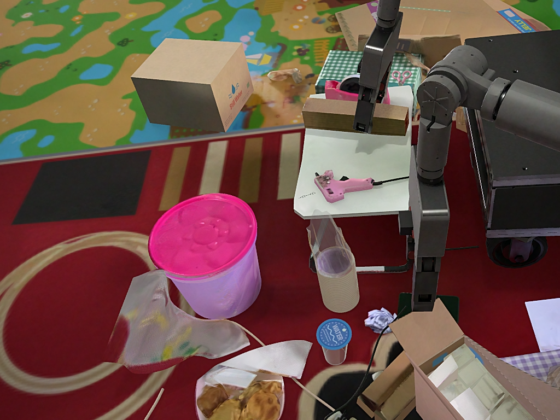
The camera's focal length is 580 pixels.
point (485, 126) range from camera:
1.24 m
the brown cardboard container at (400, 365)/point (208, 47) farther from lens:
point (208, 47)
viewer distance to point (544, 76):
1.32 m
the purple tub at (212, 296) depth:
1.41 m
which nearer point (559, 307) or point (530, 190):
point (530, 190)
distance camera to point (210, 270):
1.33 m
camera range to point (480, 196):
1.32 m
